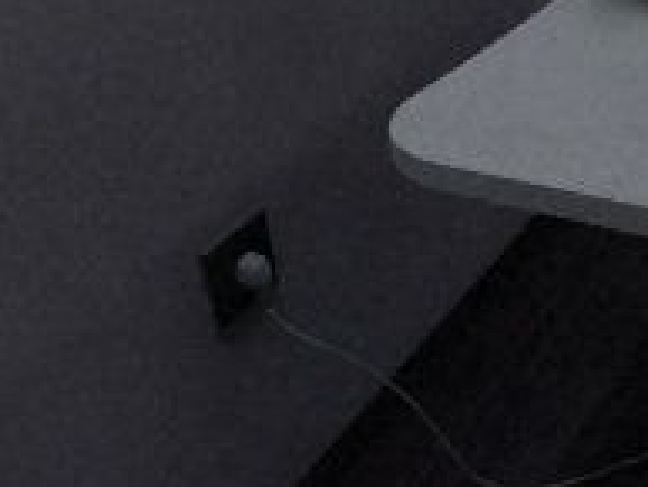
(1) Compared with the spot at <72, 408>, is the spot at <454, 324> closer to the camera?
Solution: No
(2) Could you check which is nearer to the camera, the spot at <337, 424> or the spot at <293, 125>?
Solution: The spot at <293, 125>
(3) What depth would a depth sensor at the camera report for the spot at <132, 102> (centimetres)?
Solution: 84.2 cm
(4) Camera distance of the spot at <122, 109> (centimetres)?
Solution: 83.5 cm
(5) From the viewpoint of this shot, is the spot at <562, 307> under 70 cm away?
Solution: No
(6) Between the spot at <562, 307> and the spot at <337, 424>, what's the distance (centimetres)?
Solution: 39.9 cm
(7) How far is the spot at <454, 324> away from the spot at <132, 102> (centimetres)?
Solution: 67.4 cm
